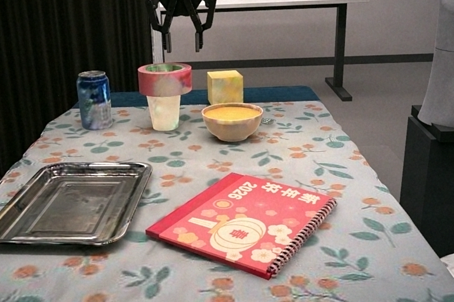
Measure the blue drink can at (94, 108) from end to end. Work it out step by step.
Real size ≈ 12.7 cm
Opposite edges: (91, 71), (97, 130)
Size in the image = sqrt((97 - 91)^2 + (130 - 71)^2) = 59 px
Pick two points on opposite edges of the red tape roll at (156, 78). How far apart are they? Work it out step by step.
Real size ≈ 10.3 cm
Opposite edges: (138, 80), (191, 78)
Size in the image = sqrt((191 - 138)^2 + (80 - 78)^2) = 53 px
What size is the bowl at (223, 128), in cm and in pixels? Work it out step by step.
Real size ≈ 10.5 cm
Opposite edges: (204, 122), (260, 122)
Size in the image = 260 - 204 = 56 px
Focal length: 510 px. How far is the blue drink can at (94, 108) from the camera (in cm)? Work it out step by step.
Distance = focal length * real size / size in the image = 510 * 12.7 / 59 = 109.8 cm
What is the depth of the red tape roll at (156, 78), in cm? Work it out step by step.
Distance = focal length * real size / size in the image = 510 * 10.3 / 53 = 99.1 cm
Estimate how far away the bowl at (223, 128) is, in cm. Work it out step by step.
Distance = focal length * real size / size in the image = 510 * 10.5 / 56 = 95.6 cm
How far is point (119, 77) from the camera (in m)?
1.36
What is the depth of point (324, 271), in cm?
56.1
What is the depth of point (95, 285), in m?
0.56
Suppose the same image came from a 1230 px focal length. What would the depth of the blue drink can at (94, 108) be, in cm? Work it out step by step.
Distance = focal length * real size / size in the image = 1230 * 12.7 / 59 = 264.8 cm
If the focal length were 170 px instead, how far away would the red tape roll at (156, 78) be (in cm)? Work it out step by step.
Distance = focal length * real size / size in the image = 170 * 10.3 / 53 = 33.0 cm
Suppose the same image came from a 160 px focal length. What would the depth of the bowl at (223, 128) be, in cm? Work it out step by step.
Distance = focal length * real size / size in the image = 160 * 10.5 / 56 = 30.0 cm
